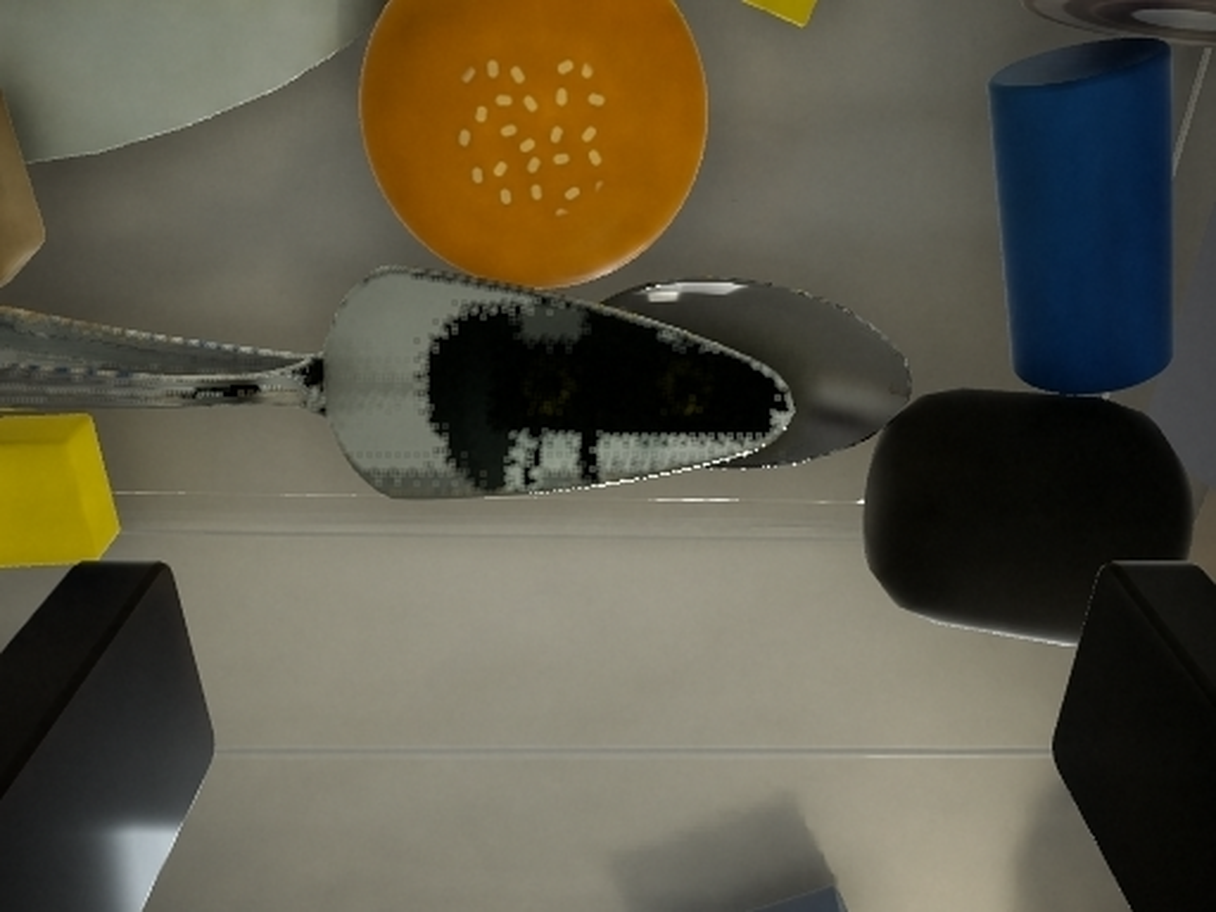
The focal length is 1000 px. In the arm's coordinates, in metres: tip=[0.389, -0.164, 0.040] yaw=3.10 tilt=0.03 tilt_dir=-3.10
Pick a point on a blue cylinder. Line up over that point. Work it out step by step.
Blue cylinder: pixel (1110, 188)
Where the gripper would land: (602, 261)
Error right in the image: about 0.084 m
Error up in the image: about 0.016 m
Image right, in the arm's axes = (cos(yaw), sin(yaw)) = (cos(3.10), sin(3.10)) = (-0.999, 0.042)
Image up, in the arm's axes = (-sin(yaw), cos(yaw)) = (-0.042, -0.999)
Move = error right * image right + error up * image up = 0.084 * (-0.999, 0.042) + 0.016 * (-0.042, -0.999) = (-0.085, -0.012) m
Target = tip + move = (0.389, -0.164) + (-0.085, -0.012) = (0.304, -0.176) m
Distance to move = sqrt((-0.085)^2 + (-0.012)^2) = 0.086 m
Lined up before moving (within 0.02 m)? 0.086 >= 0.02, so no
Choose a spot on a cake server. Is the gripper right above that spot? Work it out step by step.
Cake server: pixel (528, 364)
Where the gripper would land: (602, 261)
Error right in the image: about -0.014 m
Error up in the image: about -0.021 m
Image right, in the arm's axes = (cos(yaw), sin(yaw)) = (cos(3.10), sin(3.10)) = (-0.999, 0.042)
Image up, in the arm's axes = (-sin(yaw), cos(yaw)) = (-0.042, -0.999)
Move = error right * image right + error up * image up = -0.014 * (-0.999, 0.042) + (-0.021) * (-0.042, -0.999) = (0.015, 0.020) m
Target = tip + move = (0.389, -0.164) + (0.015, 0.020) = (0.404, -0.144) m
Distance to move = sqrt(0.015^2 + 0.020^2) = 0.025 m
Lined up (within 0.02 m)? 0.025 >= 0.02, so no
